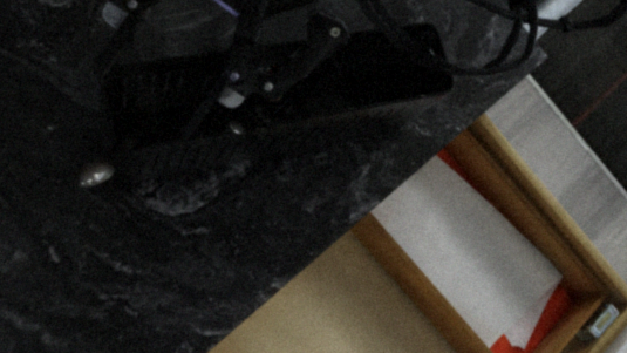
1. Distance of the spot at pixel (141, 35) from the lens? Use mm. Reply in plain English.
It's about 699 millimetres away.
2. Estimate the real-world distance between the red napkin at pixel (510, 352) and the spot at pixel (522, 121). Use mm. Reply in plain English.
Around 1001 millimetres, point to point.
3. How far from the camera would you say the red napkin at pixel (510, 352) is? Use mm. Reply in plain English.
About 860 millimetres.
